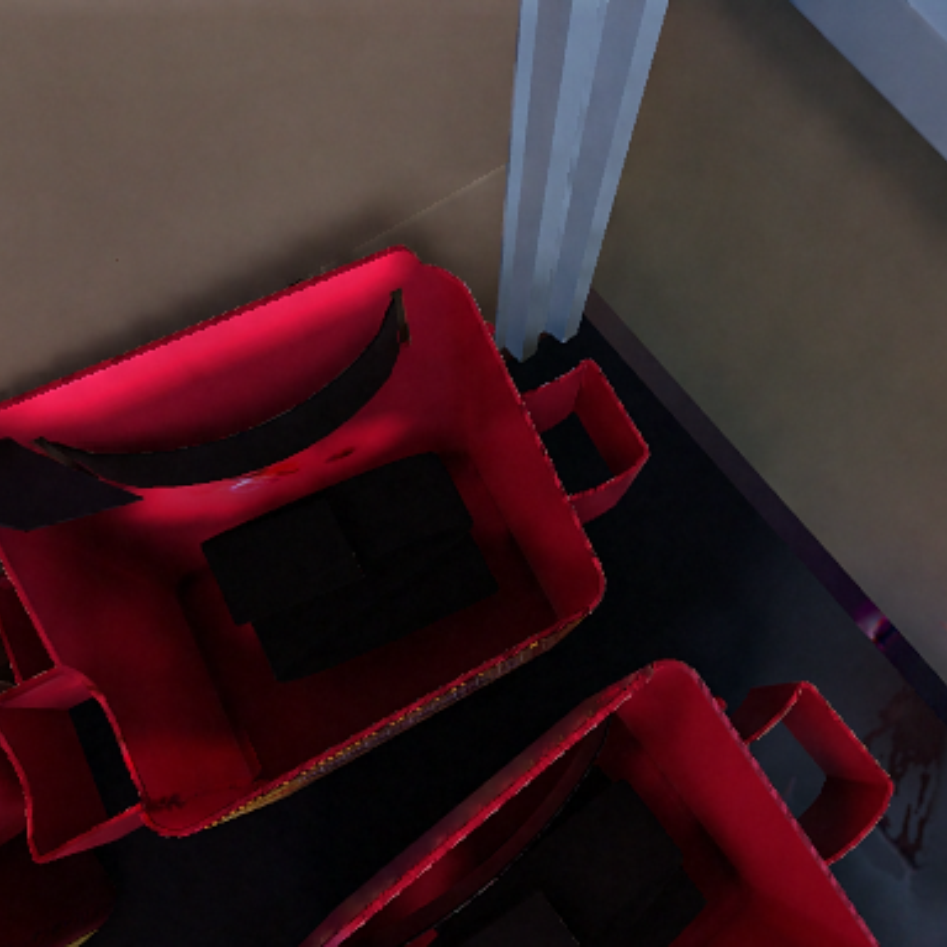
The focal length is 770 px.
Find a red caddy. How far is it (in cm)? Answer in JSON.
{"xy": [326, 615], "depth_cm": 28.2}
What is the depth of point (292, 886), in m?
0.31
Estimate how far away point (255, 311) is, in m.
0.21
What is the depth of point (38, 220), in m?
0.17
